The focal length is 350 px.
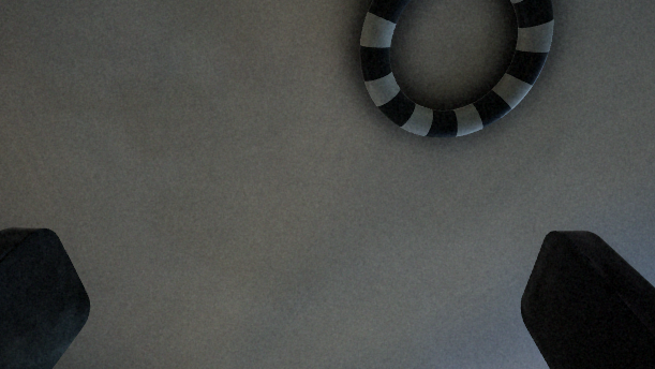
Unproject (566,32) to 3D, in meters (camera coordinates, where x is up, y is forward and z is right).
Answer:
(0.051, 0.115, 0.080)

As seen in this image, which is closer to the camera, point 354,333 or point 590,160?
point 590,160

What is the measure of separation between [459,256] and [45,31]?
18.4cm

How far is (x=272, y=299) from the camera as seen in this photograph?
178 millimetres

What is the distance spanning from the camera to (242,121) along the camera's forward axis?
13.2 centimetres

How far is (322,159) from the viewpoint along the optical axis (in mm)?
139

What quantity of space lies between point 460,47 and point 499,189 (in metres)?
0.06

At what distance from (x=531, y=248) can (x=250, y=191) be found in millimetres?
130

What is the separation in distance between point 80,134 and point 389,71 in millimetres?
119

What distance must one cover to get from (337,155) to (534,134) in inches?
3.00

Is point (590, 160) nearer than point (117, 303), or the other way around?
point (590, 160)

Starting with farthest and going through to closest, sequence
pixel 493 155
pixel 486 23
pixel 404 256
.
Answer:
pixel 404 256
pixel 493 155
pixel 486 23

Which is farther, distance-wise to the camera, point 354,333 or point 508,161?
point 354,333

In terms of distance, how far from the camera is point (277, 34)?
4.62 inches

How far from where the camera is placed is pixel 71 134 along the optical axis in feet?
0.45

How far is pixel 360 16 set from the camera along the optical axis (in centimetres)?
11.4

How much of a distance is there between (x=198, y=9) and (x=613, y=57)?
141 millimetres

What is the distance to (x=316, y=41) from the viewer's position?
0.12 metres

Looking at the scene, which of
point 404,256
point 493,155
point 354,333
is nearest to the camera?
point 493,155

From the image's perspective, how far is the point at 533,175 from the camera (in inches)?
5.54

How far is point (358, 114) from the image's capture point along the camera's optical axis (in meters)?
0.13

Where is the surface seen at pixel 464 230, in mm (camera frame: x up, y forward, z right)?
(-20, 155, 62)

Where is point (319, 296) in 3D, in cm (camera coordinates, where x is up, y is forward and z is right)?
(-5.7, 17.6, -0.4)
